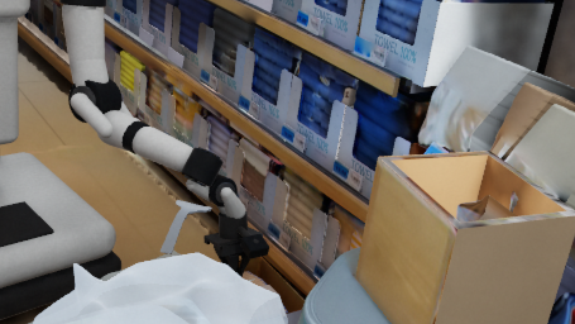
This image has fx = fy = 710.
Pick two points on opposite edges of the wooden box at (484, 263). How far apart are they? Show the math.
True span ≈ 28.1 cm
Opposite edges: (362, 240), (562, 278)
Span in the image = √((562 - 362)² + (278 - 240)²) = 204 px
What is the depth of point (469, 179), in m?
1.070
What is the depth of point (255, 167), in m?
1.822
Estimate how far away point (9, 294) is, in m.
1.442
